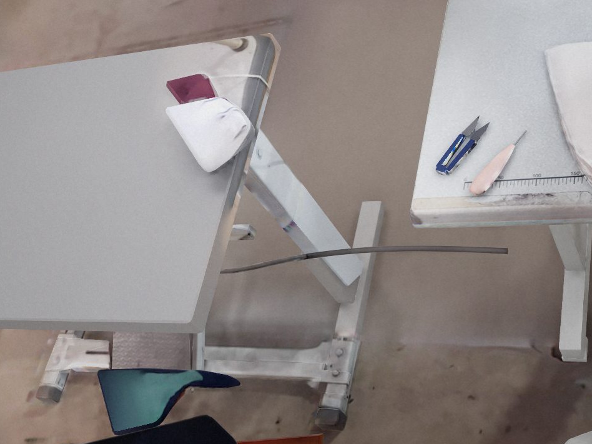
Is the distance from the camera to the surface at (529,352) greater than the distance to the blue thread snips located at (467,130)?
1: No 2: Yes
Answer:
2: Yes
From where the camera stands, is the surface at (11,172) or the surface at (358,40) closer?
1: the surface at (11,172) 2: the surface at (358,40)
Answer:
1: the surface at (11,172)
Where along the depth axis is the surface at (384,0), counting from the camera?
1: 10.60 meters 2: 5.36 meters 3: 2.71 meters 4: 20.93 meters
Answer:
3: 2.71 meters
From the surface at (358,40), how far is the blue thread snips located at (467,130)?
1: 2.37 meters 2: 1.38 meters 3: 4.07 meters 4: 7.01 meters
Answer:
2: 1.38 meters
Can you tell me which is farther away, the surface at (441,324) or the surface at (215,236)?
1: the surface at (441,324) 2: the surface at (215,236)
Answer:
1: the surface at (441,324)
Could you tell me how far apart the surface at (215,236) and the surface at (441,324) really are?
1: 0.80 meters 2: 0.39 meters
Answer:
1: 0.80 meters
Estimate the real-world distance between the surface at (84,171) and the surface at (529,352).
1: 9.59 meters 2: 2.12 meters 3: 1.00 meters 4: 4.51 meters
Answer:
3: 1.00 meters
